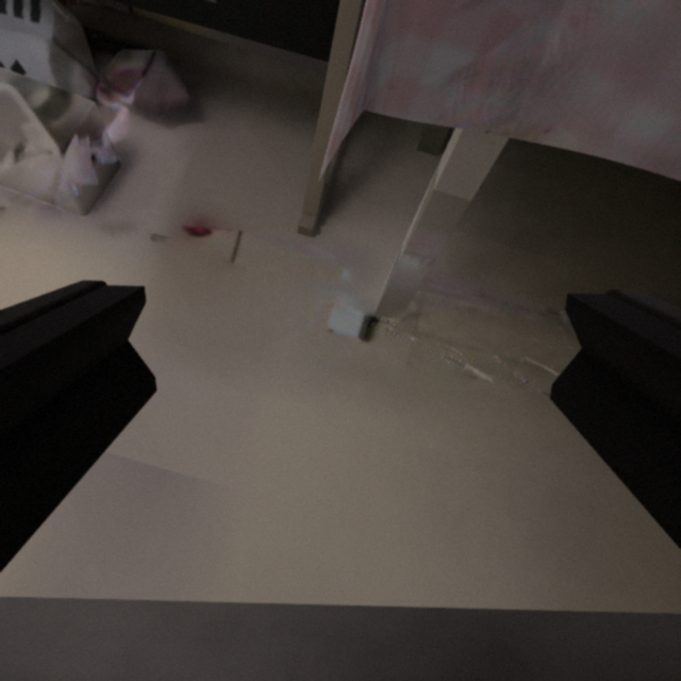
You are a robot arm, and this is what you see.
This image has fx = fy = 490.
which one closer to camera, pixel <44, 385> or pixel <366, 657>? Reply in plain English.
Going with pixel <366, 657>.
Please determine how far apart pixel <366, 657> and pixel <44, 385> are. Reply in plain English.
About 0.060 m.
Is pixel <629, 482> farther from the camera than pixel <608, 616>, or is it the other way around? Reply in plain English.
It's pixel <629, 482>.
